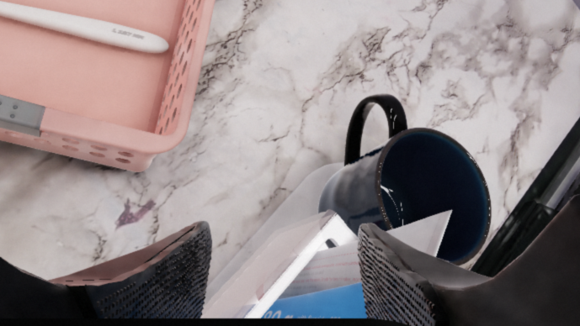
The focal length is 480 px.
**Depth reading at the clear plastic box located at (274, 276)? Measure in inches. Roughly is fine. Tell me briefly.**
Its depth is about 10 inches.

**Distance of the surface at (347, 271) from camera < 4 inches? Return a boolean.**
False

**how far away is the clear plastic box located at (274, 276) from the surface at (323, 163)
Measure in inches. Roughly is fine. Tell me briefly.**
The distance is about 6 inches.

**Distance of the white toothbrush located at (30, 14) relative to the surface at (265, 110)? Measure in inches. Roughly is fine. Tell me briefly.**
Straight line: 7 inches.

**the depth at the surface at (295, 106)? Measure in inches. Roughly is fine. Tell me briefly.**
It's about 15 inches away.

**Tell me how far into the scene the white toothbrush located at (30, 14) sits, measured from the camera. Measure in inches. Roughly is fine. Tell me briefly.**
The depth is 12 inches.

